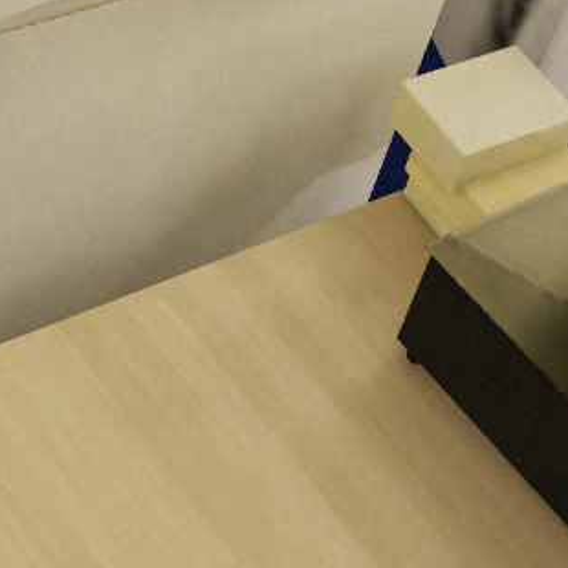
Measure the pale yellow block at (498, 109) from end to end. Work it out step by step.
Physical span ≈ 16.9 cm
Edge pixels: (408, 144), (555, 87)
Apparent span = sqrt((555 - 408)^2 + (144 - 87)^2) = 158 px
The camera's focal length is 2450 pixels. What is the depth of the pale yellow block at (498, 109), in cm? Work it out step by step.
Distance from the camera = focal length * physical span / apparent span = 2450 * 16.9 / 158 = 262.1 cm
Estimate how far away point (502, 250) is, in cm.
232.2
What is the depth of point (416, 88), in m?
2.506
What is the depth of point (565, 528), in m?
2.330
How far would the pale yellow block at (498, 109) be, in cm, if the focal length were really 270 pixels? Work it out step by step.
Distance from the camera = focal length * physical span / apparent span = 270 * 16.9 / 158 = 28.9 cm
